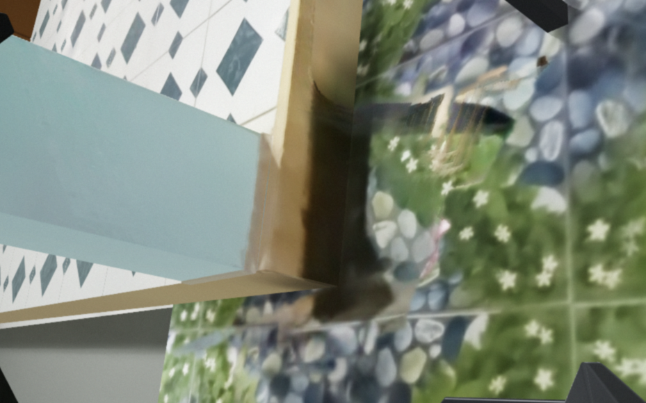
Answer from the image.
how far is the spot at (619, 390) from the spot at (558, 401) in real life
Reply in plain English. 49.7 centimeters or so.
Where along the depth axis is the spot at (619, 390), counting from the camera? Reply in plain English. I'd estimate 9.6 centimeters.
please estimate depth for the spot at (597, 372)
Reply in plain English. Looks like 10.1 centimeters.
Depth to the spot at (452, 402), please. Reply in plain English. Around 62.7 centimeters.
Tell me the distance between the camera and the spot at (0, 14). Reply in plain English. The spot at (0, 14) sits about 45.2 centimeters away.
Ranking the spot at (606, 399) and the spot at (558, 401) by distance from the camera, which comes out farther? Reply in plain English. The spot at (558, 401) is further away.
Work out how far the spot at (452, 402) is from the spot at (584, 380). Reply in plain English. Roughly 55.8 centimeters.
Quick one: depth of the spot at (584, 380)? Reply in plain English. Its depth is about 10.4 centimeters.
